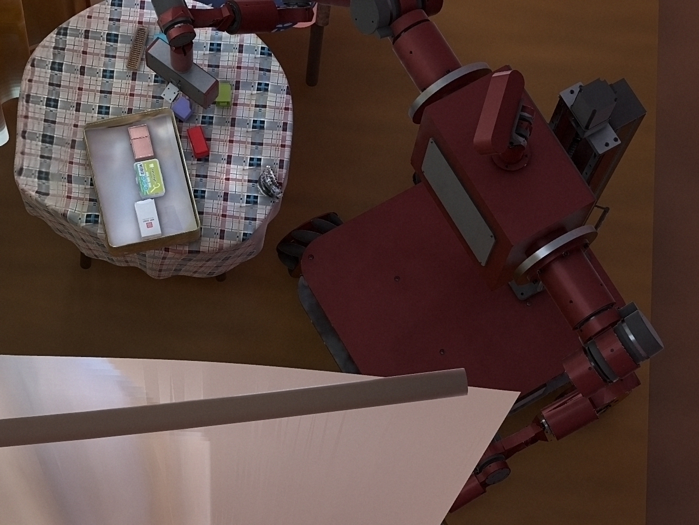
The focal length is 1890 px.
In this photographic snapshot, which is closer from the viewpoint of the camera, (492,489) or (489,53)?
(492,489)

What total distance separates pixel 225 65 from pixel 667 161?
48.71 inches

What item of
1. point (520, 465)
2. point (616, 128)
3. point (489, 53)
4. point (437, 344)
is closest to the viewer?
point (616, 128)

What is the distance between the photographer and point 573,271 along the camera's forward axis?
11.132ft

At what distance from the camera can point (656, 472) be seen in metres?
4.46

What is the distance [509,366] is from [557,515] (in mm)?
455

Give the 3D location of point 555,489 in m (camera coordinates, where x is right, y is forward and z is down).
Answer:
(0.483, 4.430, 0.532)

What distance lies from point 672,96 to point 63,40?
1.59m

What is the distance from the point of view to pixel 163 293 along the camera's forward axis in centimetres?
451.7

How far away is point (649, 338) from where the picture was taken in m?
3.35

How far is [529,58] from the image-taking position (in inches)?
188.20

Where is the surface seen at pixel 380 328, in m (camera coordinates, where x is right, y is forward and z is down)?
(0.068, 4.177, 0.146)

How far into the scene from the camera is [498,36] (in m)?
4.79

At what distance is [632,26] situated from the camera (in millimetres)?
4829

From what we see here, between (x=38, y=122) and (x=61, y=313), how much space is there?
0.61 metres

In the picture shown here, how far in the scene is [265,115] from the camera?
4.09 meters

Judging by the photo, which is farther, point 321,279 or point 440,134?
point 321,279
